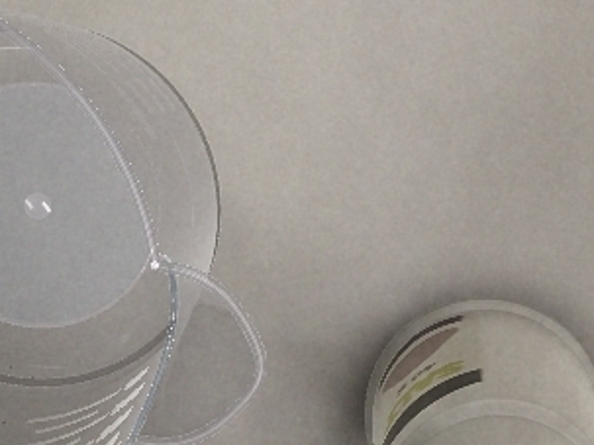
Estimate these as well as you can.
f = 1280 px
The small shaker at (534, 371) sits 0.203 m from the camera.
The range from the camera to the point at (471, 269) is 0.238 m.
The real-world distance between the small shaker at (534, 371) and the point at (300, 55) is approximately 0.073 m.
The range from the camera to the point at (300, 55) is 0.235 m.
